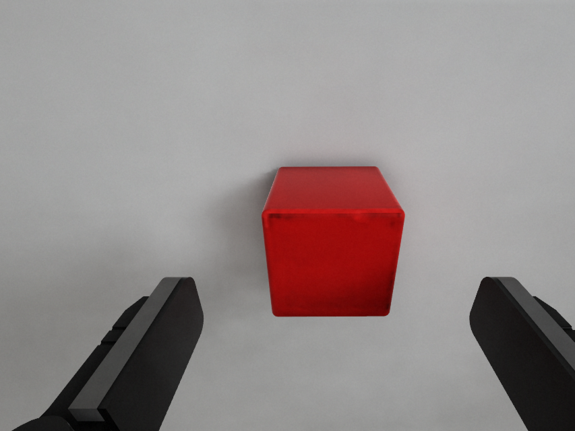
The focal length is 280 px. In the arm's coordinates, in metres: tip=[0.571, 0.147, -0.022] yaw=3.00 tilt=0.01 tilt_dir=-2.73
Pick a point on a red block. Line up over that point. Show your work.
Red block: pixel (333, 251)
Spot straight below the gripper: (335, 269)
Gap right in the image: about 0.000 m
Gap up in the image: about 0.008 m
Image right, in the arm's axes = (cos(yaw), sin(yaw)) = (cos(3.00), sin(3.00)) = (-0.990, 0.141)
Image up, in the arm's axes = (-sin(yaw), cos(yaw)) = (-0.141, -0.990)
Move = gap right * image right + gap up * image up = 0.000 * (-0.990, 0.141) + 0.008 * (-0.141, -0.990) = (-0.001, -0.008) m
New position = tip + move = (0.571, 0.147) + (-0.001, -0.008) = (0.570, 0.139) m
Length of the move = sqrt((-0.001)^2 + (-0.008)^2) = 0.008 m
Already lined up (within 0.02 m)? 0.008 < 0.02, so yes
